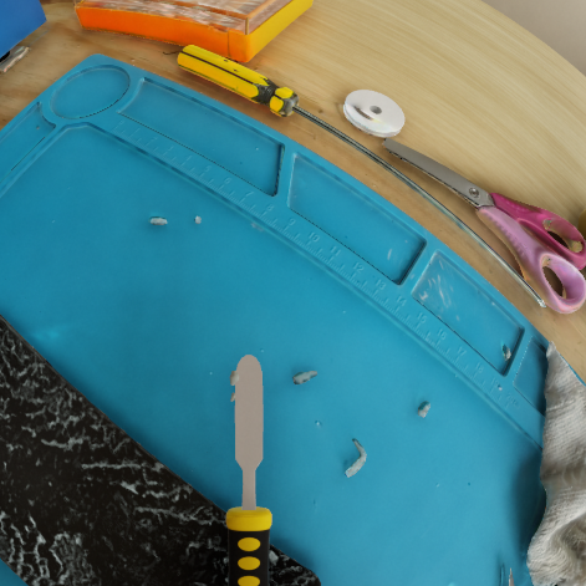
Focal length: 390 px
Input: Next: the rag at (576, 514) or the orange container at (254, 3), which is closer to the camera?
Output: The rag.
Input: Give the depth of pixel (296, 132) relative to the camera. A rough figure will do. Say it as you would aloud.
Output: Seventeen centimetres.
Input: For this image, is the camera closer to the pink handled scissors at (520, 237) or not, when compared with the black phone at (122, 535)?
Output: No.
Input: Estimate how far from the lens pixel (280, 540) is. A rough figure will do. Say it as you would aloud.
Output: Eleven centimetres.
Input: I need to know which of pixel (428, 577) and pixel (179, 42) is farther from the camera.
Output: Pixel (179, 42).
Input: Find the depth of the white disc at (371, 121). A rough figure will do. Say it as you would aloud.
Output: Seventeen centimetres.
